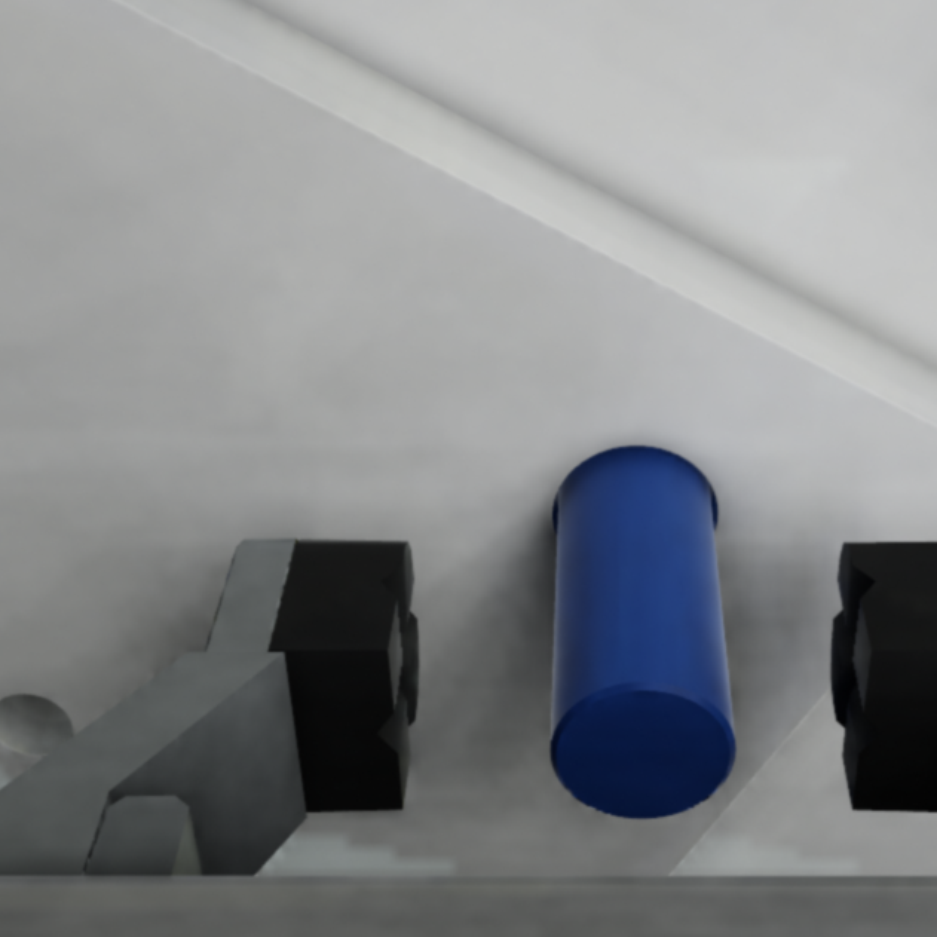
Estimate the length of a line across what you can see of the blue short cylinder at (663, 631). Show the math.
Real size ≈ 1.5 cm
Endpoints: (554, 631), (724, 631)
Size in pixels = 724 - 554 = 170 px
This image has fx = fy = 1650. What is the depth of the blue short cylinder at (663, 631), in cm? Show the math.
Distance from the camera = focal length · real size / size in pixels = 1650 · 1.5 / 170 = 14.6 cm
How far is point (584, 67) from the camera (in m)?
0.157
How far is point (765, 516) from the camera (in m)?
0.170
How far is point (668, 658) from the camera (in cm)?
13.9
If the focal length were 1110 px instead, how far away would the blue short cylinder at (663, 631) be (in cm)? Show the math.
Distance from the camera = focal length · real size / size in pixels = 1110 · 1.5 / 170 = 9.8 cm
